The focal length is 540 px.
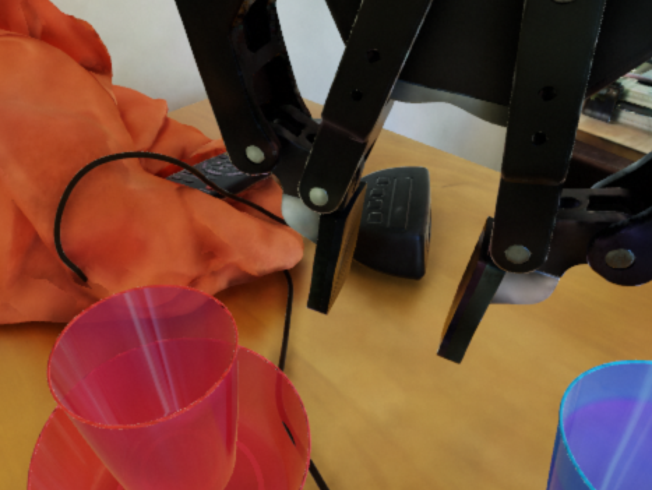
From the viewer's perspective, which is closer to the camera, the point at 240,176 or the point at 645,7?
the point at 645,7

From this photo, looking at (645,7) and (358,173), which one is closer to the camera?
(645,7)

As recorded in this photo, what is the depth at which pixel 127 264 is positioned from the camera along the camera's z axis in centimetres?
32.3

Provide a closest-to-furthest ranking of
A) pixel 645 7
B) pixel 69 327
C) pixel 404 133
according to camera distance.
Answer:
1. pixel 645 7
2. pixel 69 327
3. pixel 404 133

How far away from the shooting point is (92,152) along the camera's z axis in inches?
12.57

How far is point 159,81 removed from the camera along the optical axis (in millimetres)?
672

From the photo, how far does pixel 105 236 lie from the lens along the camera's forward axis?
31.8 centimetres

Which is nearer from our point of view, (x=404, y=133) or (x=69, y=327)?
(x=69, y=327)

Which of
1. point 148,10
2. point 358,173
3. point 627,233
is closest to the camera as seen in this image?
point 627,233

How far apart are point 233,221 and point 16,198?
132mm

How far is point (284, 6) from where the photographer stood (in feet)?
2.486

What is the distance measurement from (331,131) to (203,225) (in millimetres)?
222

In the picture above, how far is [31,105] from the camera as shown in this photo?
30.5 centimetres

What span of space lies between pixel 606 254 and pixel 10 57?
0.333m

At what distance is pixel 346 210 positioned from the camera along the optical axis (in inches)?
5.82

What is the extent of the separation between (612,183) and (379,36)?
0.224 feet

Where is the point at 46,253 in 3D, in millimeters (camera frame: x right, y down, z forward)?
(-185, 5, 336)

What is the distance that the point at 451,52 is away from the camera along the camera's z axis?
0.112 metres

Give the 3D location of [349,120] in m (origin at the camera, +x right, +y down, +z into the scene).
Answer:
(0.005, -0.027, 0.120)

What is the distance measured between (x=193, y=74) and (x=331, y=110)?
63.9 centimetres

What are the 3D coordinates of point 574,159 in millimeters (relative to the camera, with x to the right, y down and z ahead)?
(269, -93, 644)

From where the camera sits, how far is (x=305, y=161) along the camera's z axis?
14.1 cm
